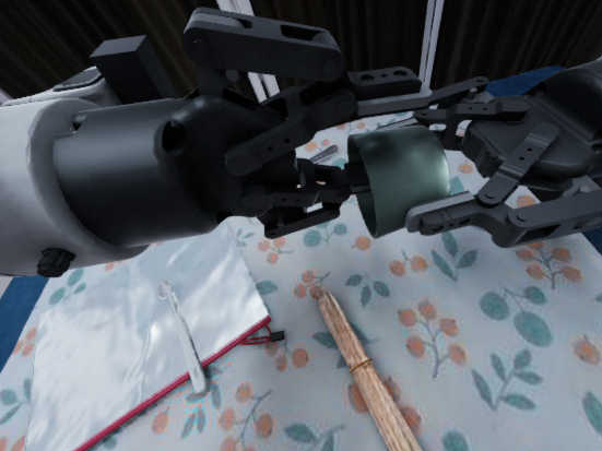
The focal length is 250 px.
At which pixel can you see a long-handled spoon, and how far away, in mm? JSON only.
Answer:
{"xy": [162, 292], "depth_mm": 402}

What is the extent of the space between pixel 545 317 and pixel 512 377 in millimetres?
77

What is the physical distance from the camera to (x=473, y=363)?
25.2cm

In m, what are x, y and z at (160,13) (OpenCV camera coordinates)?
(-0.279, -0.433, 0.503)

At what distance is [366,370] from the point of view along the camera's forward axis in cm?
26.6

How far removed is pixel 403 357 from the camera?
0.273m

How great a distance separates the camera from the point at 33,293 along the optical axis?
0.491 meters

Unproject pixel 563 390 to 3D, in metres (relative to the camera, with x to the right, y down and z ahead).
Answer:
(0.253, 0.156, 0.222)

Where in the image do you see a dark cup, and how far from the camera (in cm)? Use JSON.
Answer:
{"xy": [391, 165], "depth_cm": 13.9}

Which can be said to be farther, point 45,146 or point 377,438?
point 377,438

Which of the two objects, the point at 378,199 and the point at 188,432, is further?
the point at 188,432

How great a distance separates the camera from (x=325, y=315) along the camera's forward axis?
0.317 metres

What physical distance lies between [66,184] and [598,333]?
441mm

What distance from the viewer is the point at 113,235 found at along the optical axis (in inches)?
4.90

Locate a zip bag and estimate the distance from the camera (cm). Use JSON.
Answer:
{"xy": [109, 380], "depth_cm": 35.2}

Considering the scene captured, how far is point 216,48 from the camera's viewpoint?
8.7 centimetres

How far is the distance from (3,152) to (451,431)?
1.209 ft

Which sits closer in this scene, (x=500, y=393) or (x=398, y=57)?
(x=500, y=393)

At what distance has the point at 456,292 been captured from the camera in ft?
0.952

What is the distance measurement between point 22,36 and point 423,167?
786mm
